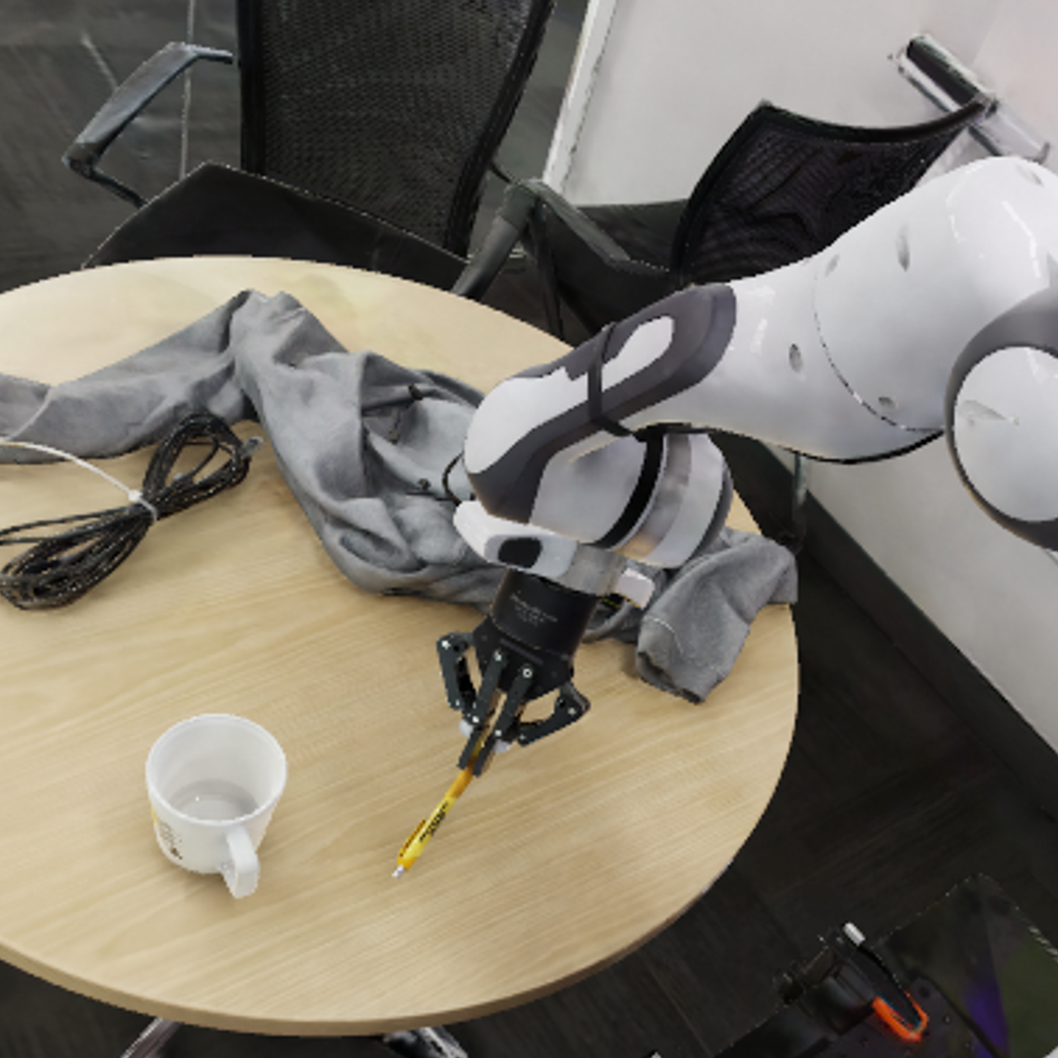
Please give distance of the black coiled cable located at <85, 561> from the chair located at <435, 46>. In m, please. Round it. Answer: 1.16 m
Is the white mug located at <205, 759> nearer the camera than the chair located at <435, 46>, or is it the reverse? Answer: The white mug
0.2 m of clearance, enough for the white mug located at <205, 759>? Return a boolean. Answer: True
